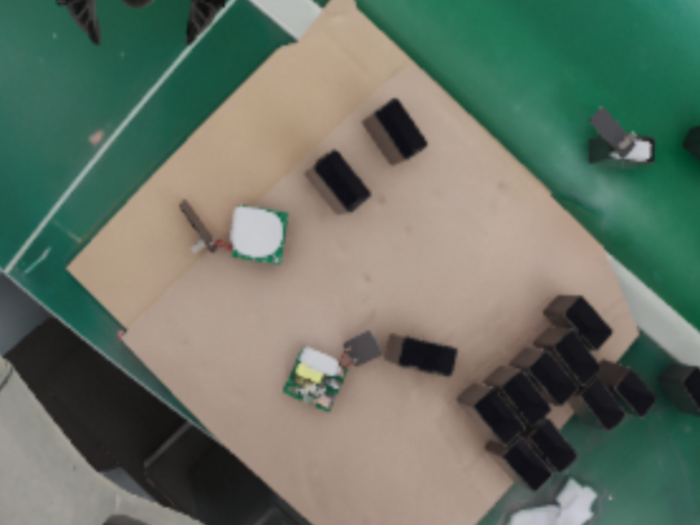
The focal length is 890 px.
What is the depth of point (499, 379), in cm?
84.4
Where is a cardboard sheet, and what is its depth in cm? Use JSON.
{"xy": [233, 336], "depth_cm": 79.6}
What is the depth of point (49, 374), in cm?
134.7
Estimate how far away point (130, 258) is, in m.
0.773
